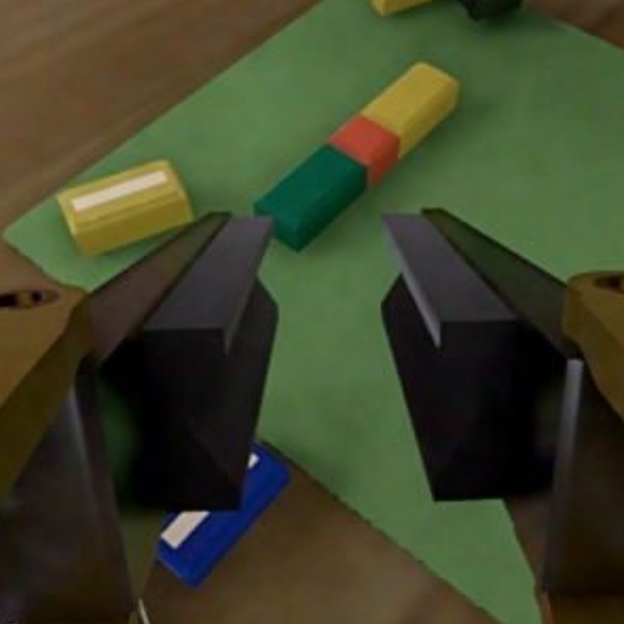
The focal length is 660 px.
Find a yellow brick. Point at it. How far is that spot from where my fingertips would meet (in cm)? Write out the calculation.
Where the fingertips would meet: pixel (328, 268), depth ≈ 12.6 cm
Yellow brick: pixel (127, 195), depth ≈ 18.1 cm
Forward = object depth − fingertip depth = 18.1 − 12.6 = 5.5 cm
Right of the fingertips ≈ -5.8 cm
Down from the fingertips ≈ -2.9 cm
Straight-line distance = √(forward² + right² + down²) = √(5.5² + (-5.8)² + (-2.9)²) = 8.5 cm
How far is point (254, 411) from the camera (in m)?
0.085
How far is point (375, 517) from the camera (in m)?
0.153
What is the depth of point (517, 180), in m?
0.205
